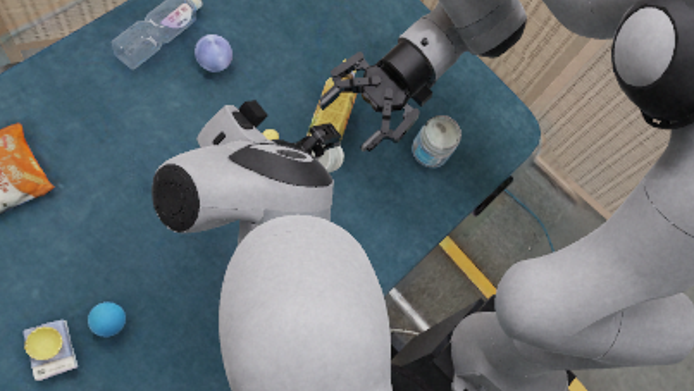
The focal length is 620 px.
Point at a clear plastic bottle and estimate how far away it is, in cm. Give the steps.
Position in the image: (167, 12)
Edges: (118, 58), (192, 2)
Apparent size = √((192 - 118)² + (58 - 2)²) = 93 px
Real size ≈ 16.1 cm
Distance = focal length × real size / apparent size = 620 × 16.1 / 93 = 107.3 cm
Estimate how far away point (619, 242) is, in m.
0.647
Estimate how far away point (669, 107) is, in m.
0.547
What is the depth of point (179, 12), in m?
1.081
